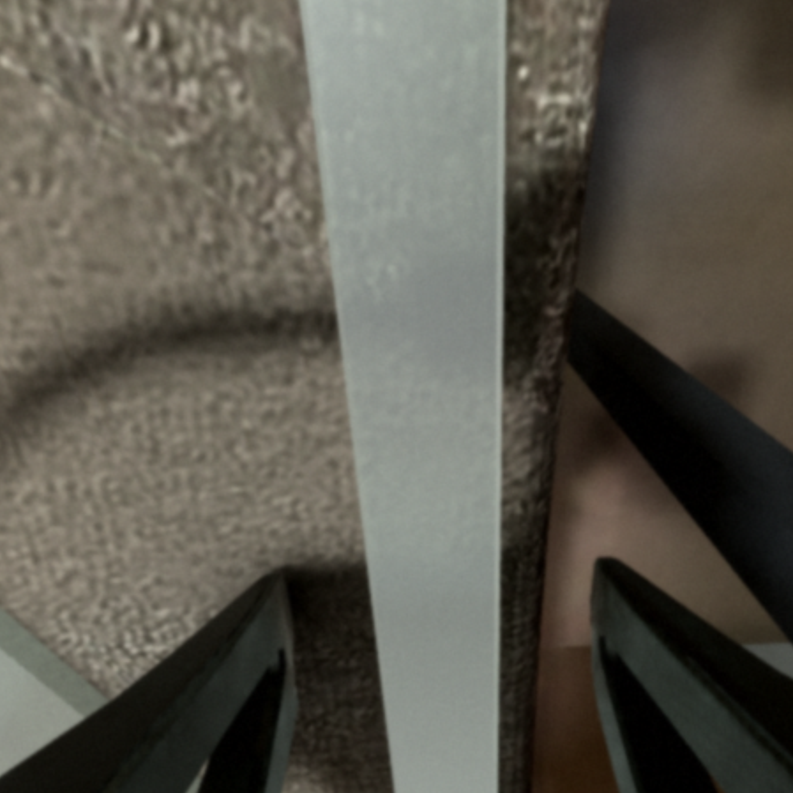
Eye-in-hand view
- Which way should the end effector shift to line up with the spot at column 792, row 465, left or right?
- right
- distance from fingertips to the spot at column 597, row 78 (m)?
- approximately 0.083 m
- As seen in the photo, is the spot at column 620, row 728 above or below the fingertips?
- below
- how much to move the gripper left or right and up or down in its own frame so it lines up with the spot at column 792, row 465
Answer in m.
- 0.177 m right, then 0.064 m down
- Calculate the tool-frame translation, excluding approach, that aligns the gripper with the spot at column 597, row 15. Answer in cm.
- 1.9 cm right, then 8.6 cm up
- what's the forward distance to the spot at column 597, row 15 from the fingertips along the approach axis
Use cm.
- approximately 0.6 cm
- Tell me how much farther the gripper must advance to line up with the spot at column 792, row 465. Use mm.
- approximately 142 mm
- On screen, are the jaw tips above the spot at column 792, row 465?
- no
